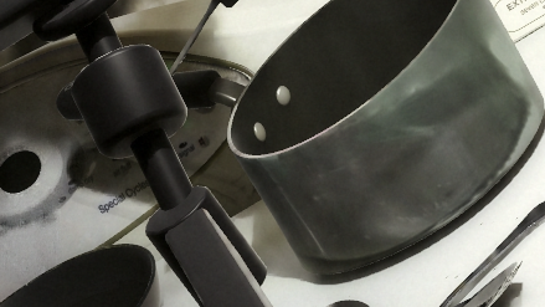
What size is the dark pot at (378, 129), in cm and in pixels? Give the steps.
True size ≈ 18.3 cm
Edge pixels: (250, 180), (515, 45)
Size in the image = √((515 - 250)² + (180 - 45)²) = 297 px
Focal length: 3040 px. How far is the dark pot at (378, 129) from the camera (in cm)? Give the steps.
Depth = focal length · true size / size in the image = 3040 · 18.3 / 297 = 187.3 cm
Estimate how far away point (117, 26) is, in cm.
214.1
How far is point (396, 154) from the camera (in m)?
1.825
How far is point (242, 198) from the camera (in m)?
2.091
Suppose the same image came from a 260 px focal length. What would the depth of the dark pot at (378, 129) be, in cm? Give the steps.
Depth = focal length · true size / size in the image = 260 · 18.3 / 297 = 16.0 cm
